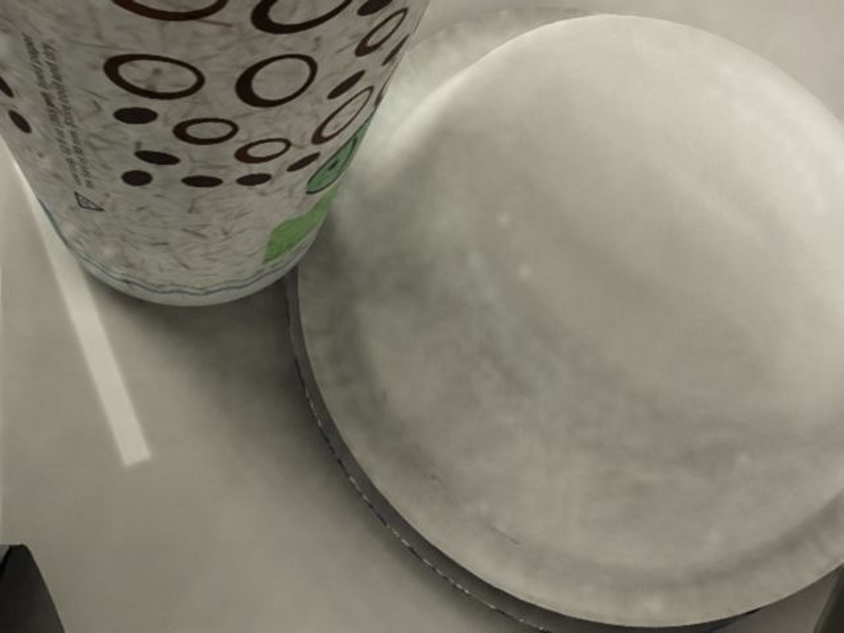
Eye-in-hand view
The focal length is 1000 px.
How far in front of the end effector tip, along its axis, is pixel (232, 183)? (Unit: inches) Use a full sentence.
Counting only the direction the gripper points, pixel (232, 183) is ahead of the jaw tips by 2.0 inches.
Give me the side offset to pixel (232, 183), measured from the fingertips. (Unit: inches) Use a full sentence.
The arm's lateral step to align the jaws with pixel (232, 183) is 1.2 inches left.
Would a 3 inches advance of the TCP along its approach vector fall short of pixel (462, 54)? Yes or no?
Yes
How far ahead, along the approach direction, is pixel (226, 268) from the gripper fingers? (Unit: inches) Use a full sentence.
Along the tool axis, pixel (226, 268) sits beyond the tool tip by 2.8 inches.
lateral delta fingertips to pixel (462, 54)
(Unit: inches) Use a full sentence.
Measured left/right from the fingertips, pixel (462, 54) sits 0.3 inches right.
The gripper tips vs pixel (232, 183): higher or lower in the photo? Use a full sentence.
In the photo, the gripper tips appear lower than pixel (232, 183).
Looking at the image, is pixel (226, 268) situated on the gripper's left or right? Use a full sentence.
Pixel (226, 268) is positioned to the gripper's left.
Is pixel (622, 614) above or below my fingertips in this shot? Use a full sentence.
In the shot, pixel (622, 614) is below the fingertips.
